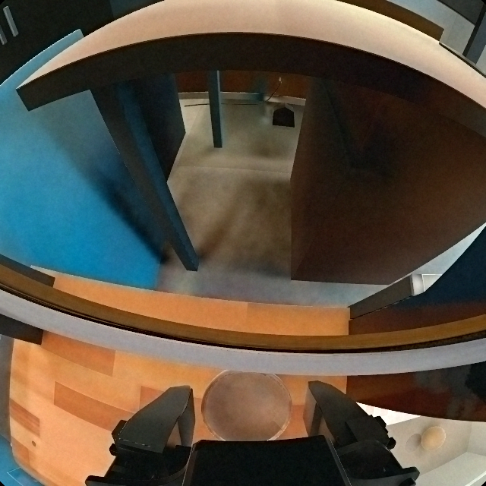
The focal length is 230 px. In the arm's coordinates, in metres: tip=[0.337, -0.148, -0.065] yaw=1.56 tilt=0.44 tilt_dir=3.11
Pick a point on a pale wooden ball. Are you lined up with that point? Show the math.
Pale wooden ball: at (427, 434)
Where the gripper would land: (248, 389)
Offset right in the image ~ 0.271 m
Offset up in the image ~ -0.151 m
Image right, in the arm's axes = (cos(yaw), sin(yaw)) = (cos(1.56), sin(1.56)) = (0.011, 1.000)
Image up, in the arm's axes = (-sin(yaw), cos(yaw)) = (-1.000, 0.011)
Move = offset right * image right + offset up * image up = 0.271 * (0.011, 1.000) + (-0.151) * (-1.000, 0.011) = (0.154, 0.269) m
Target = tip + move = (0.337, -0.148) + (0.154, 0.269) = (0.491, 0.121) m
Distance to move = sqrt(0.154**2 + 0.269**2) = 0.310 m
Lined up (within 0.02 m)? 0.310 >= 0.02, so no
